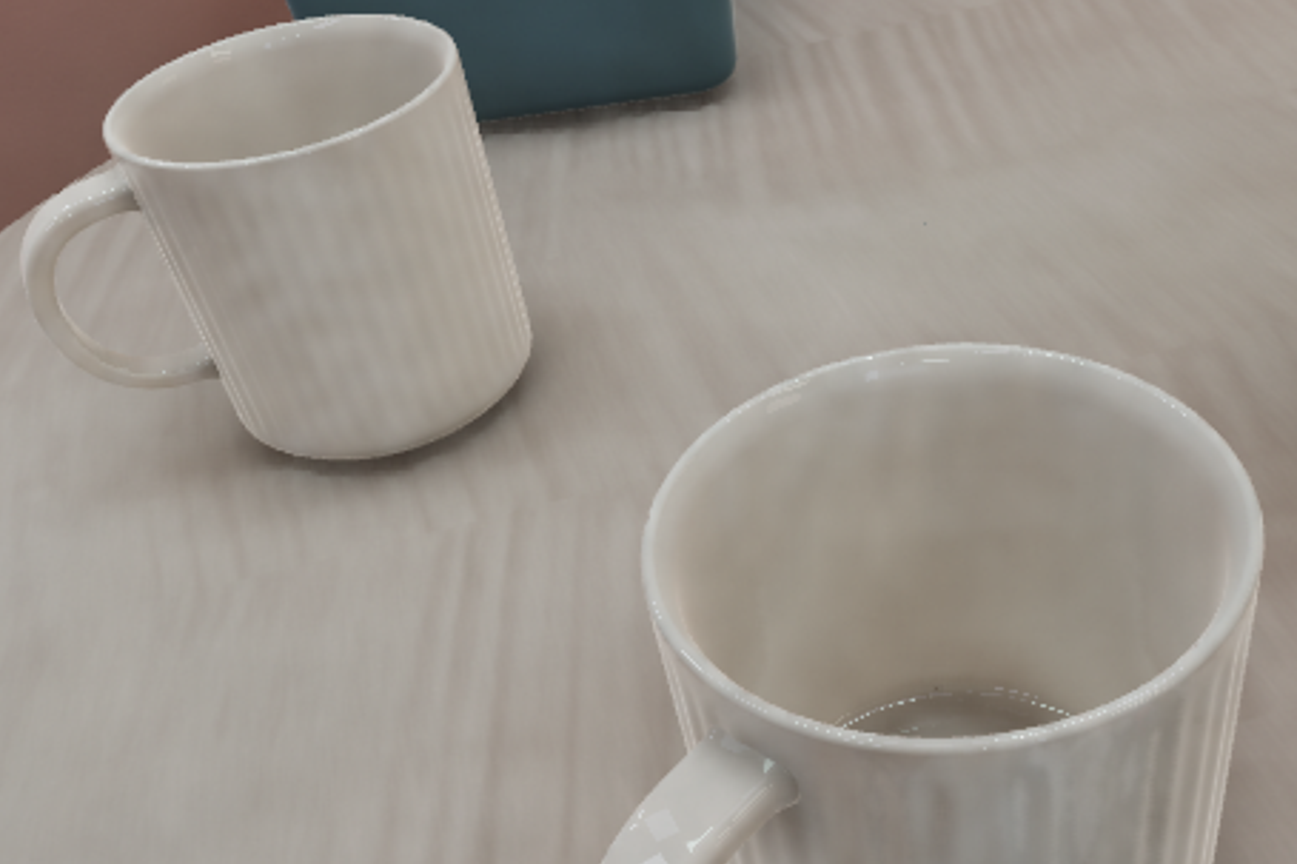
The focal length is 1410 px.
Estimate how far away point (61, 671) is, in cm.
34.8
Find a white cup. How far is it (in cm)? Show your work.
Position in the image: (255, 181)
Opposite edges: (34, 318), (495, 197)
Span in the image = √((495 - 34)² + (318 - 197)²) = 477 px
Physical span ≈ 12.2 cm
Depth = focal length · physical span / span in the image = 1410 · 12.2 / 477 = 36.1 cm
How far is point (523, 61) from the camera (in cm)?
53.5
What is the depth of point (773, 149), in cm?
51.5
